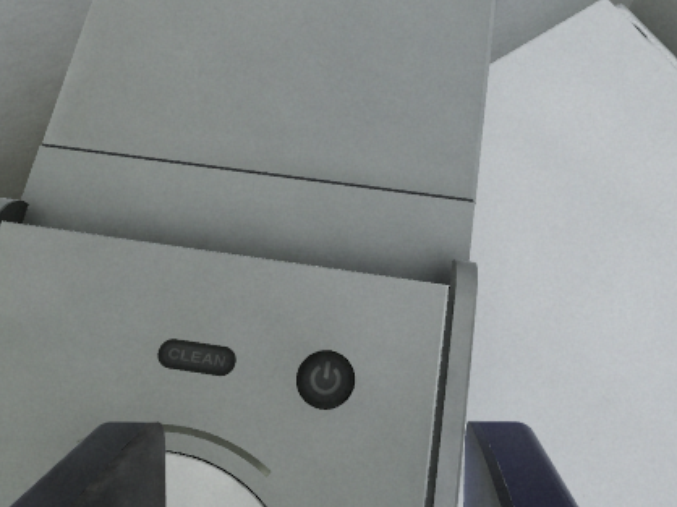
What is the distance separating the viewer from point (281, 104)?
189 mm

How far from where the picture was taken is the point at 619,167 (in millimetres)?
502

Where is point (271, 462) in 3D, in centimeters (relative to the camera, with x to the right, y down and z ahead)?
(-1.3, 4.0, 14.7)

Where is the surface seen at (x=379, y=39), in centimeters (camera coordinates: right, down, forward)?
(1.1, -5.6, 19.4)

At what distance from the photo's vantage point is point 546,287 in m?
0.475

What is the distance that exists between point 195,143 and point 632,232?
378mm

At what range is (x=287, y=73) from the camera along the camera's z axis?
192 mm

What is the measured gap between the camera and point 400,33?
0.639 ft

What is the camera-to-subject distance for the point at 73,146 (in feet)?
0.612

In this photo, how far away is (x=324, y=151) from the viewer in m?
0.184

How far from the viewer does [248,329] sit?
156mm

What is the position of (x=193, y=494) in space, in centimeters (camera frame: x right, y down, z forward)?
(-2.7, 4.6, 14.5)

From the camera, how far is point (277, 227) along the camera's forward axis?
0.177 metres
